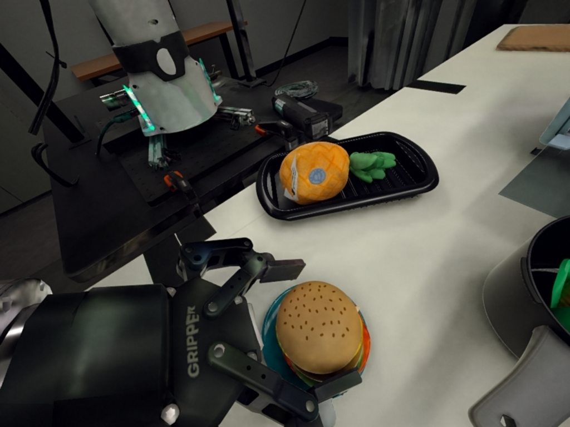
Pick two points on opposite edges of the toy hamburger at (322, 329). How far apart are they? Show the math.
True size ≈ 6.5 cm
Opposite edges: (279, 345), (361, 317)
Size in the image = √((361 - 279)² + (345 - 317)²) = 87 px
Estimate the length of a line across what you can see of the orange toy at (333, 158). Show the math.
True size ≈ 6.4 cm
Opposite edges: (329, 142), (343, 188)
Size in the image = √((343 - 329)² + (188 - 142)²) = 48 px
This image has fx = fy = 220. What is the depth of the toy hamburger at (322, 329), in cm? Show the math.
Depth = focal length × true size / size in the image = 220 × 6.5 / 87 = 16.4 cm
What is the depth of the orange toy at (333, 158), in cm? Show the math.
Depth = focal length × true size / size in the image = 220 × 6.4 / 48 = 29.3 cm
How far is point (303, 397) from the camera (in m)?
0.122
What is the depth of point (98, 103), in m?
0.888
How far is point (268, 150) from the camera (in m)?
0.448
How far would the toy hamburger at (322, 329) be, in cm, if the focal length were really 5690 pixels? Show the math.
Depth = focal length × true size / size in the image = 5690 × 6.5 / 87 = 425.1 cm
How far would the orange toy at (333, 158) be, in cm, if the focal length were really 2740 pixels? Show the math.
Depth = focal length × true size / size in the image = 2740 × 6.4 / 48 = 365.3 cm
